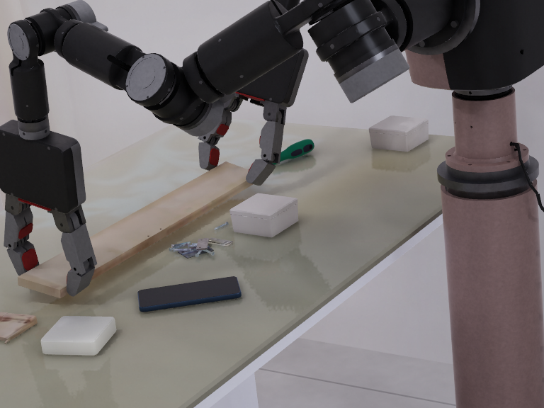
Looking through the camera, the green screwdriver seen at [302, 145] is about 2.91 meters away.
Pixel [109, 270] has a depth from the camera of 2.45 meters.
In the real scene, the light wooden plank seen at [167, 210] and the black phone seen at [184, 290] are separated by 0.31 meters, point to point.
The photo places the white box seen at [248, 214] at a depth of 2.52 meters.
